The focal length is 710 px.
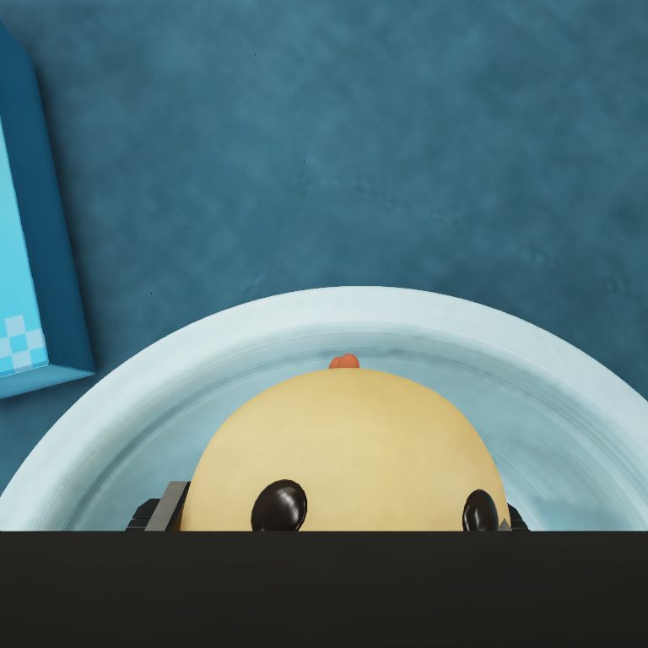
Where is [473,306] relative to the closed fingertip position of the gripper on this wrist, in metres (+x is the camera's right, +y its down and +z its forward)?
(0.047, -0.058, 0.020)

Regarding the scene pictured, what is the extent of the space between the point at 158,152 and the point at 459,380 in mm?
183

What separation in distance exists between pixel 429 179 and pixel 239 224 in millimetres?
90

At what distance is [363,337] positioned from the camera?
23.4 centimetres

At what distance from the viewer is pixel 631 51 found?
1.107 ft

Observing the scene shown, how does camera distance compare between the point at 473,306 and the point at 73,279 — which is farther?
the point at 73,279

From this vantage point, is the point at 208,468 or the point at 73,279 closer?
the point at 208,468

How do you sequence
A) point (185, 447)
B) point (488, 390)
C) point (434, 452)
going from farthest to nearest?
point (185, 447) > point (488, 390) > point (434, 452)

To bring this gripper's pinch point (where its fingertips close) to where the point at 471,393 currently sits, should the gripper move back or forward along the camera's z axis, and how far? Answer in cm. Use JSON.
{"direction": "forward", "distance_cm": 5.0}

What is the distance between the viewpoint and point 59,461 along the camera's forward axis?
223 millimetres

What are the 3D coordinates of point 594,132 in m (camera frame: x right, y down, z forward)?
(0.126, -0.089, 0.332)

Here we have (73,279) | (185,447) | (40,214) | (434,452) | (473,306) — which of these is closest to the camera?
(434,452)

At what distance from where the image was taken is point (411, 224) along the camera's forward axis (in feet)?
1.075

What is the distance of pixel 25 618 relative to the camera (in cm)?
4.0

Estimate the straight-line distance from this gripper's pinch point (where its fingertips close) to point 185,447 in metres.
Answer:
0.083

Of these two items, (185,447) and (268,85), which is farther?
(268,85)

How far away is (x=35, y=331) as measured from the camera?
271mm

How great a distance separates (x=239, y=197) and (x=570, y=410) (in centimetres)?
18.0

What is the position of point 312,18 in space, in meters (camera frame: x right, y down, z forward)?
(-0.006, -0.148, 0.345)

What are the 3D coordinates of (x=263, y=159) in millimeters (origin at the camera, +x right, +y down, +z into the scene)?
(-28, -77, 334)

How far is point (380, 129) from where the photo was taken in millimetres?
335

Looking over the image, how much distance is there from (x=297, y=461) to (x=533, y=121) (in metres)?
0.236

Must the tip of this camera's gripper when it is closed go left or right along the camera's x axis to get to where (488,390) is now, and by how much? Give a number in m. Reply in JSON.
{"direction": "right", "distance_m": 0.056}

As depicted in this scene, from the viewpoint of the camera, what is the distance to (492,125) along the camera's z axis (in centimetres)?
33.4

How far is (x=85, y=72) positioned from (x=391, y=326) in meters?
0.218

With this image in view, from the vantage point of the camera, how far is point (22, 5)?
351 millimetres

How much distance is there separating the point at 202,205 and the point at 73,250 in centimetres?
6.3
